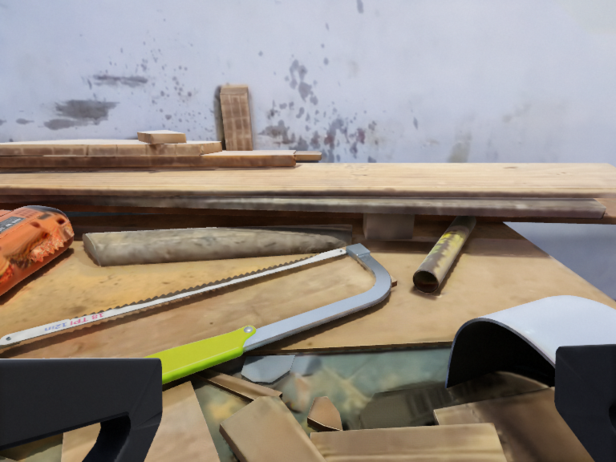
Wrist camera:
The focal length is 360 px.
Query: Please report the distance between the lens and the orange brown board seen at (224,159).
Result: It's about 48.1 centimeters away.
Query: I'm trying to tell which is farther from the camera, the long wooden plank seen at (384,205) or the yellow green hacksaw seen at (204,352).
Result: The long wooden plank is the farther one.
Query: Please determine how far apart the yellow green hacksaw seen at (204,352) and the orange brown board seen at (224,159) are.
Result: Close to 28.8 centimeters.
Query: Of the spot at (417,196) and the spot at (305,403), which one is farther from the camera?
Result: The spot at (417,196) lies farther out.
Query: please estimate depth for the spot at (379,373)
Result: That's 26.9 centimeters.
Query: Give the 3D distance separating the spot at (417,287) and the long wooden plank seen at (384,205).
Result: I get 10.4 centimeters.
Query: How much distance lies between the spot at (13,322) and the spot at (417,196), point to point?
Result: Around 42.3 centimeters.
